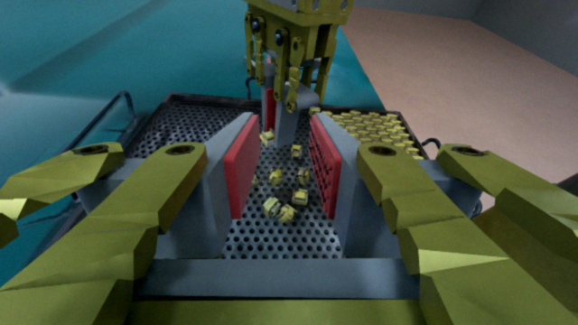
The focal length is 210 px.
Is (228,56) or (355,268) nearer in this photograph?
(355,268)

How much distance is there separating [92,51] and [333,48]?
55.4 cm

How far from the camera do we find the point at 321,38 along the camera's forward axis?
14.5 cm

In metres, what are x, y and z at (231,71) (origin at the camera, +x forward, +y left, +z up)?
(0.444, 0.123, 0.195)

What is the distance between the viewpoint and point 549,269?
207 mm

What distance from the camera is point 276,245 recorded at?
0.210 meters

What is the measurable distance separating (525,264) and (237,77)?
1.678ft

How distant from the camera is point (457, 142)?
5.221ft

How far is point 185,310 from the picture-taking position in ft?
0.067

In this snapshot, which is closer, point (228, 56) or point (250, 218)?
point (250, 218)

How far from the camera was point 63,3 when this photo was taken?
1.981ft

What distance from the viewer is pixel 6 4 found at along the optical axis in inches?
21.72

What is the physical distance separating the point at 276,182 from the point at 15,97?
17.05 inches

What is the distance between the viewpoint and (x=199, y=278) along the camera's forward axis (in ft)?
0.078

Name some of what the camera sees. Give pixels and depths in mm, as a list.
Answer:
- loose yellow component (268, 205): 223 mm

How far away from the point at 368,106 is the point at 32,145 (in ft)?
1.698

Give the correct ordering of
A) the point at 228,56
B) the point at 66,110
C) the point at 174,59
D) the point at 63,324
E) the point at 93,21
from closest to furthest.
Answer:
the point at 63,324 → the point at 66,110 → the point at 174,59 → the point at 228,56 → the point at 93,21

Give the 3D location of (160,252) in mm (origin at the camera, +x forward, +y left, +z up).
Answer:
(53, 33, -23)
